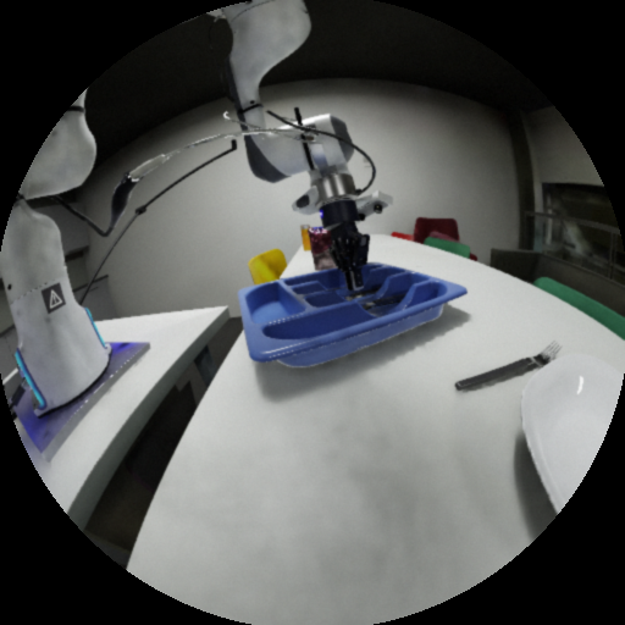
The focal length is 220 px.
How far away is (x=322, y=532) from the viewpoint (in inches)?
3.39

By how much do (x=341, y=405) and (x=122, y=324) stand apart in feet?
1.882

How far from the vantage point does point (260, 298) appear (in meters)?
0.442

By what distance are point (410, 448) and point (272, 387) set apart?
0.152 m

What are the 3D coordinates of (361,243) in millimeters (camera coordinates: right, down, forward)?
(86, -120, 361)

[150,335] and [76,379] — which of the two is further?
[150,335]

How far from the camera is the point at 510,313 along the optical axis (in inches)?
11.39

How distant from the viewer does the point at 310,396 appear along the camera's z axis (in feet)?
0.685

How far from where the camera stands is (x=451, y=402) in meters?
0.167

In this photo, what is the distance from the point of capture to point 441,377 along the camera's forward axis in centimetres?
19.9

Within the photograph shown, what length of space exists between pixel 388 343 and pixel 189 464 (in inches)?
10.43

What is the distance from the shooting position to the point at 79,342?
0.550 feet

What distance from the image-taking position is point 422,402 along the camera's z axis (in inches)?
6.93

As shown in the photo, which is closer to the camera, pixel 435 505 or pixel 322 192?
pixel 435 505

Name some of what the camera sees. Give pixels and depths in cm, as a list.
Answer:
- blue cutlery tray [274,317]: 39.5 cm

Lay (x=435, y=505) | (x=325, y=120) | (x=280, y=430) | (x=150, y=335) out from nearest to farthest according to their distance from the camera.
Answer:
(x=435, y=505) < (x=280, y=430) < (x=325, y=120) < (x=150, y=335)

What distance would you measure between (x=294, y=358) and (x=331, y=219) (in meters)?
0.267

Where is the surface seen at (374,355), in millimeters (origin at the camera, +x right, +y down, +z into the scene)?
(75, 53, 257)
